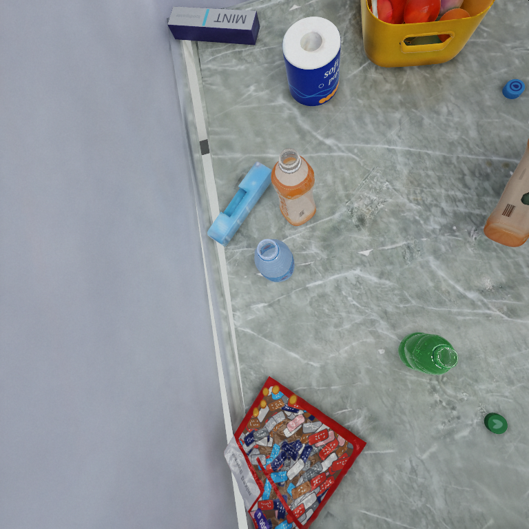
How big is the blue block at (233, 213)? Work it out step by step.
True span ≈ 17.1 cm
Edges: (215, 240), (266, 166)
Span in the image = √((266 − 215)² + (240 − 166)²) = 90 px
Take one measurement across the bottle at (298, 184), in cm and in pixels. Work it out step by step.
True span ≈ 6.2 cm
Edges: (276, 192), (314, 180)
Span in the image = √((314 − 276)² + (192 − 180)²) = 40 px
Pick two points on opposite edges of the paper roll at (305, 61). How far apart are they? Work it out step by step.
True span ≈ 10.1 cm
Edges: (284, 61), (340, 61)
Span in the image = 340 − 284 = 56 px
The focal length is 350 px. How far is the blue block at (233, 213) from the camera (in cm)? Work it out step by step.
Distance from the camera = focal length × true span ÷ span in the image = 350 × 17.1 ÷ 90 = 66.5 cm
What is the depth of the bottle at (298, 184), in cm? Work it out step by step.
Distance from the camera = focal length × true span ÷ span in the image = 350 × 6.2 ÷ 40 = 54.2 cm
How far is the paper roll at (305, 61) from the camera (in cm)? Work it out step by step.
Distance from the camera = focal length × true span ÷ span in the image = 350 × 10.1 ÷ 56 = 63.1 cm
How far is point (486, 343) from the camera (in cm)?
59.0
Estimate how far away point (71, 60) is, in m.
0.407
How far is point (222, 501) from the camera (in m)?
0.609
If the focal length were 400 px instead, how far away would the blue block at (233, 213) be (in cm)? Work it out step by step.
Distance from the camera = focal length × true span ÷ span in the image = 400 × 17.1 ÷ 90 = 76.0 cm
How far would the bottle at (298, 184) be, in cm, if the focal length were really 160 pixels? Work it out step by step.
Distance from the camera = focal length × true span ÷ span in the image = 160 × 6.2 ÷ 40 = 24.8 cm
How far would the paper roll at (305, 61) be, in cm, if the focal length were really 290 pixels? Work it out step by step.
Distance from the camera = focal length × true span ÷ span in the image = 290 × 10.1 ÷ 56 = 52.3 cm
